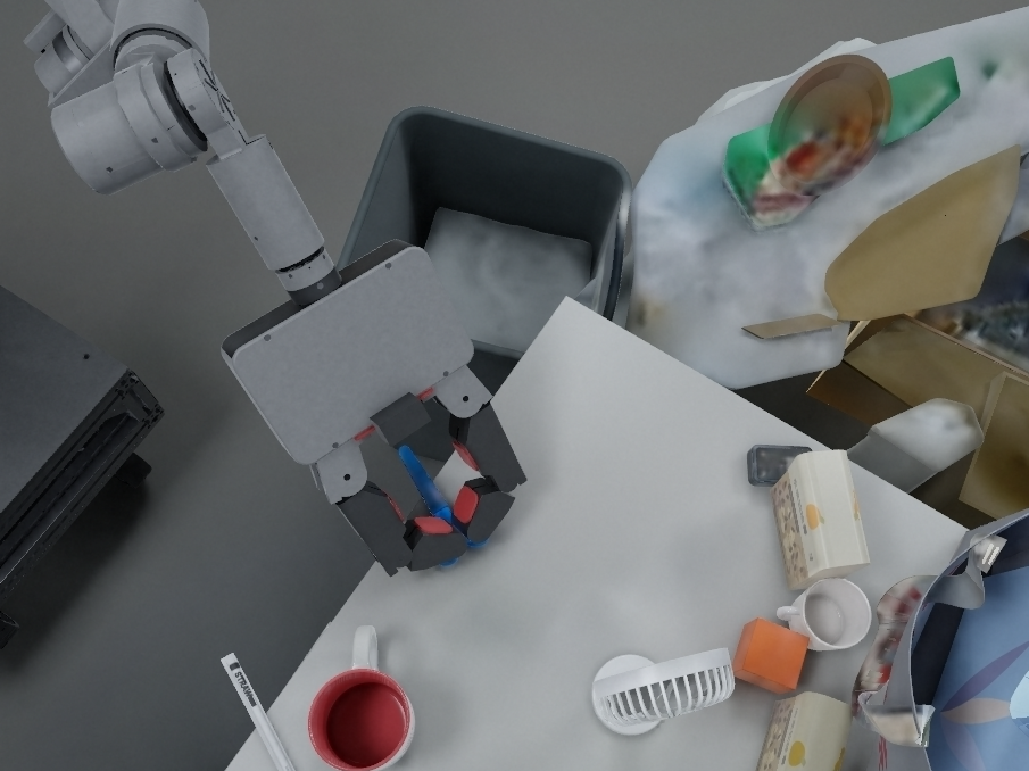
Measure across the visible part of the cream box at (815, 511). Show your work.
Physical size ≈ 11.5 cm
Edges: (803, 453), (829, 577)
Size in pixels = sqrt((829 - 803)^2 + (577 - 453)^2) = 127 px
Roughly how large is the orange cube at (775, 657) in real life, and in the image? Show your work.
Physical size ≈ 6.5 cm
Edges: (738, 645), (801, 666)
Size in pixels = sqrt((801 - 738)^2 + (666 - 645)^2) = 66 px
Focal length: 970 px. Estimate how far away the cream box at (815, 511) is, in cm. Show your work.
Distance = focal length * physical size / size in pixels = 970 * 11.5 / 127 = 87.8 cm
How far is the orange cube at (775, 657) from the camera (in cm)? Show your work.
Distance = focal length * physical size / size in pixels = 970 * 6.5 / 66 = 95.5 cm
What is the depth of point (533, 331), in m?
1.424
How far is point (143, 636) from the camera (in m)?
1.669
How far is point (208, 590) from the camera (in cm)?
170.6
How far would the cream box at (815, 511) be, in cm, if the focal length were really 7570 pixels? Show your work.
Distance = focal length * physical size / size in pixels = 7570 * 11.5 / 127 = 685.5 cm
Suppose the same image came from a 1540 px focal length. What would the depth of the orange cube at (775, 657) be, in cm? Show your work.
Distance = focal length * physical size / size in pixels = 1540 * 6.5 / 66 = 151.7 cm
